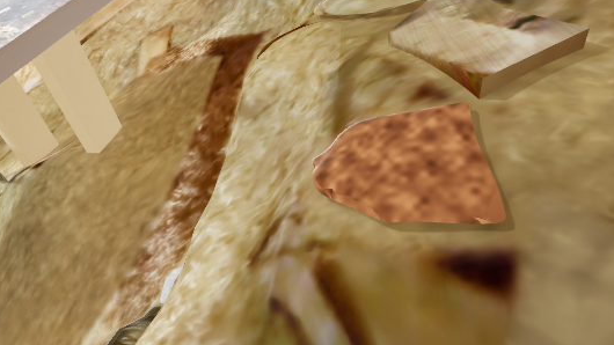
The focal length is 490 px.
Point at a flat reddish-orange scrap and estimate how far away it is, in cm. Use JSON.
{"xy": [379, 170], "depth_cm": 41.9}
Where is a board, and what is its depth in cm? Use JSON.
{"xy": [470, 36], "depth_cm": 53.4}
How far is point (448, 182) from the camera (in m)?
0.40
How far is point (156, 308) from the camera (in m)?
0.62
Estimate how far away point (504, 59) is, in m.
0.47
